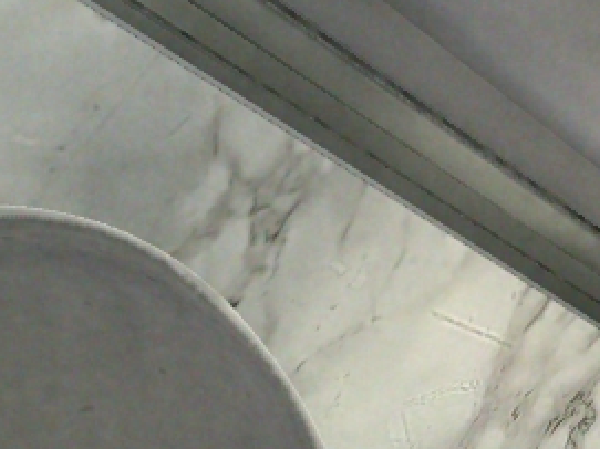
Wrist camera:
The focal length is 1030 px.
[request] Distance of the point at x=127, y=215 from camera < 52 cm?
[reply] Yes.
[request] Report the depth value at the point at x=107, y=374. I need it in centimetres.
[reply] Depth: 11.6 cm.
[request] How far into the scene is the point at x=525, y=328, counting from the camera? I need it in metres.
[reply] Around 0.321 m.
